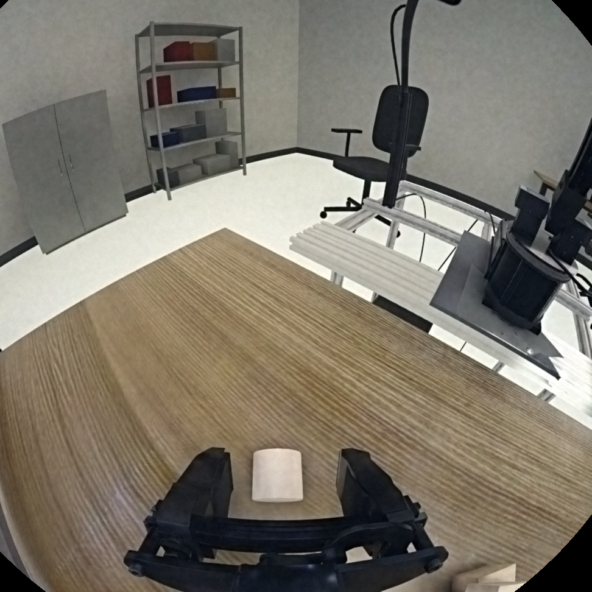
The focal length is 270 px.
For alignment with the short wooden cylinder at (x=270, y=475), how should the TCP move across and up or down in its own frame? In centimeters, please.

left 0.7, down 1.7

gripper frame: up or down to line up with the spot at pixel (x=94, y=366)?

up

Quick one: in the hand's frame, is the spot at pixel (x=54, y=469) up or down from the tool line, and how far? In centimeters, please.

down 5.6

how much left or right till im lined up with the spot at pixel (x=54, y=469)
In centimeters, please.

left 17.4

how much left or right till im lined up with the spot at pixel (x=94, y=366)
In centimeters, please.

left 17.3

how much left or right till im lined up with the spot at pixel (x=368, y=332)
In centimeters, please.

right 8.0

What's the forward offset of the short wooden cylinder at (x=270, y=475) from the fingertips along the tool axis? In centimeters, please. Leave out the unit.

1.5

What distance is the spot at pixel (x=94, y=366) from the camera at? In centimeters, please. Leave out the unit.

19.7

